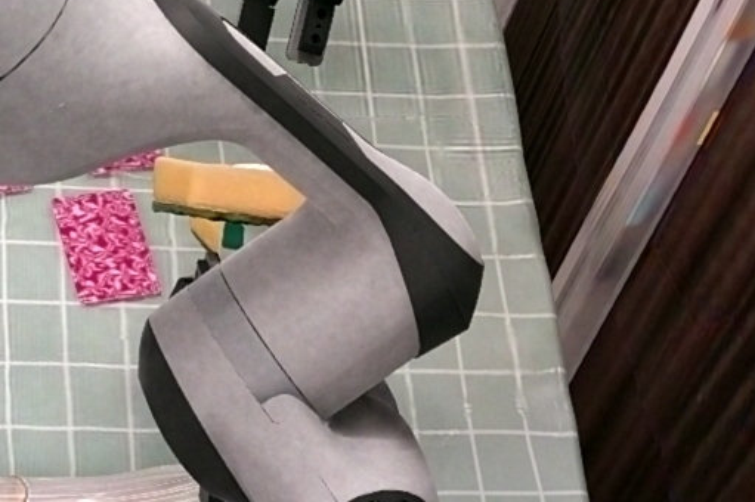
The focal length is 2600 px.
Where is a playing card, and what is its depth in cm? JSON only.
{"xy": [110, 241], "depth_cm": 176.3}
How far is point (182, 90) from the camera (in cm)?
117.2
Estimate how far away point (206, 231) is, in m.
1.72
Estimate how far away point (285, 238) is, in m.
1.29
